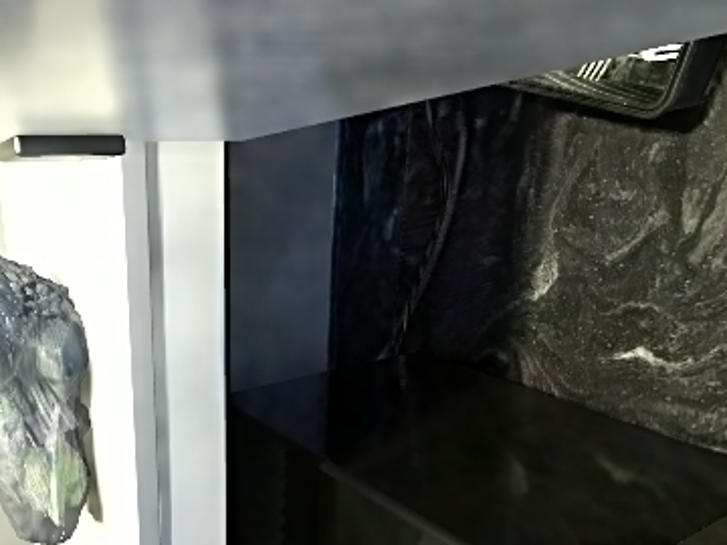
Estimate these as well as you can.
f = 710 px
the surface at <192, 358> / the surface at <259, 511> distance (metres):
0.29
the surface at <346, 412> / the surface at <574, 459> distance (metres):
0.22
the surface at <463, 166> / the surface at <206, 9> distance (metres):
0.78
the surface at <267, 99> distance to camera (metres):
0.31
